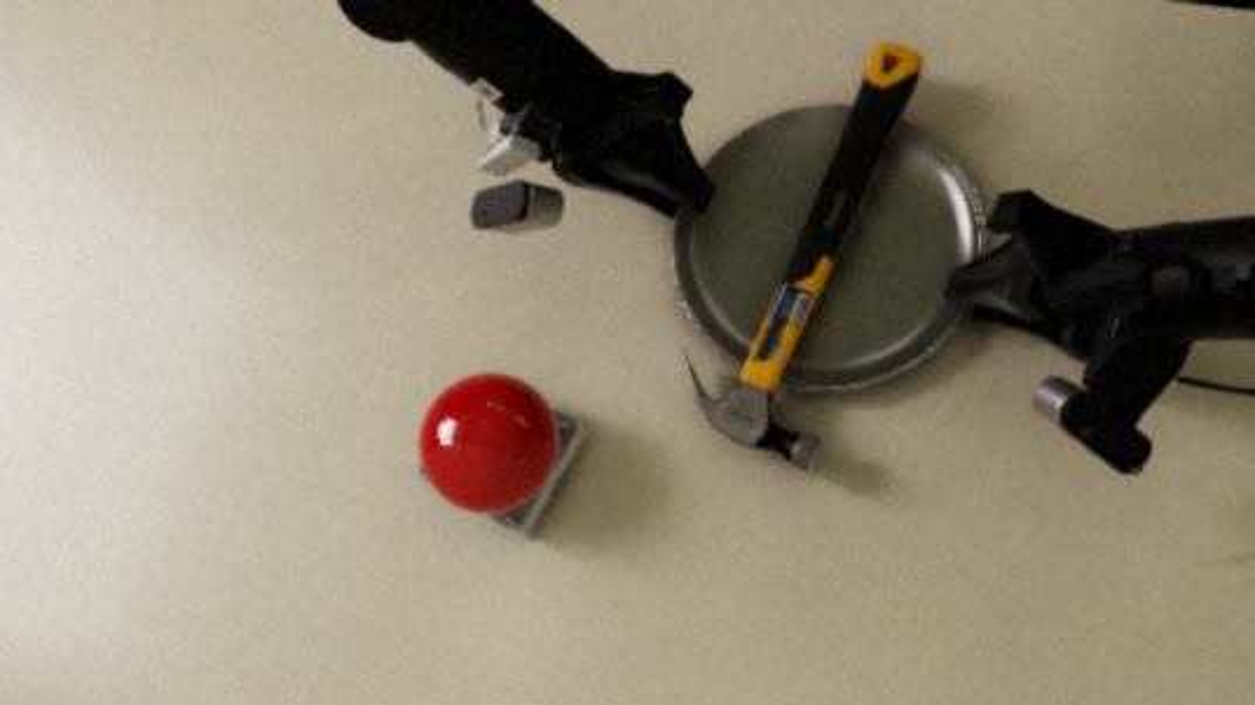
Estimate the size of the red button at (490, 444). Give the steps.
Physical size ~ 9.5 cm
Endpoints: (428, 408), (556, 482)
Apparent size = sqrt((556 - 428)**2 + (482 - 408)**2) = 148 px
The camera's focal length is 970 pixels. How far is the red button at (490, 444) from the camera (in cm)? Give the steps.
Distance from the camera = focal length * physical size / apparent size = 970 * 9.5 / 148 = 62.3 cm
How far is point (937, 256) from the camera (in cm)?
63.1
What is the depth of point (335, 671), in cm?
64.7
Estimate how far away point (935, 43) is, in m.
0.66
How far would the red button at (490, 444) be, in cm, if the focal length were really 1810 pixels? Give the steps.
Distance from the camera = focal length * physical size / apparent size = 1810 * 9.5 / 148 = 116.2 cm
